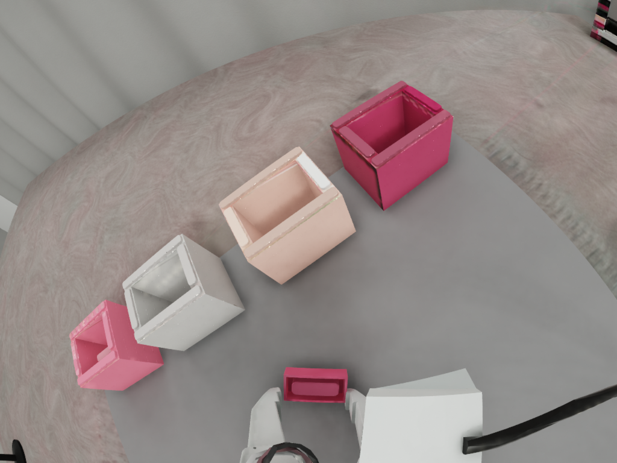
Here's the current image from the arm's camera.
| range to the peach box at (274, 225) | 21.3 cm |
| spatial distance the dark magenta box at (405, 122) to the peach box at (274, 225) | 12.4 cm |
| est. distance the pink box at (101, 354) to the small red brick at (317, 378) | 15.8 cm |
